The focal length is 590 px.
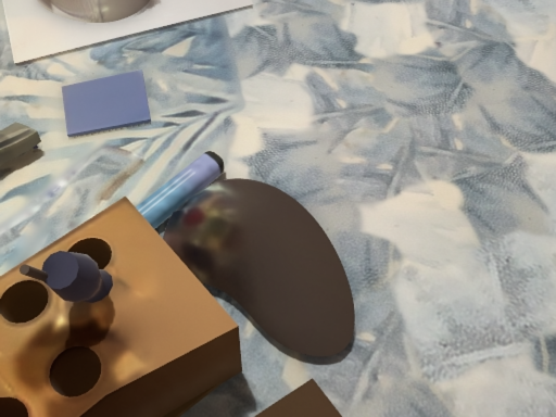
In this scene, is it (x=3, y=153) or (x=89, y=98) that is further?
(x=89, y=98)

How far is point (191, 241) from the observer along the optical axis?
0.363 metres

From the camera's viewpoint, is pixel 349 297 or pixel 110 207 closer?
pixel 110 207

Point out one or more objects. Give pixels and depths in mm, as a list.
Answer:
- white sheet [40, 39]: 489 mm
- blue screwdriver [79, 272]: 239 mm
- large purple square tile [84, 112]: 441 mm

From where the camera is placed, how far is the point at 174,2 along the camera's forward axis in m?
0.515

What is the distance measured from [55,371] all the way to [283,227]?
159 mm

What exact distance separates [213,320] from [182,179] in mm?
140

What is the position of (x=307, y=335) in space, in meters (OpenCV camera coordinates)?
(0.017, 0.071, 0.331)

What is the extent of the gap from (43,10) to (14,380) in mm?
366

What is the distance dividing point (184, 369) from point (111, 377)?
3.5cm

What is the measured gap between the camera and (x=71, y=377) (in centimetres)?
28.2

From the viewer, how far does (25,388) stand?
25.4 cm

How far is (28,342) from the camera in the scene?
26.6cm

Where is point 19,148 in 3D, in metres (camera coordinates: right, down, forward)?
(-0.179, -0.042, 0.405)

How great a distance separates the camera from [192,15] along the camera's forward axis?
0.504m

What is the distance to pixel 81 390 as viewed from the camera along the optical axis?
0.980 ft

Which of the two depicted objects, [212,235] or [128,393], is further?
[212,235]

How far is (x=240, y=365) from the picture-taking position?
0.320m
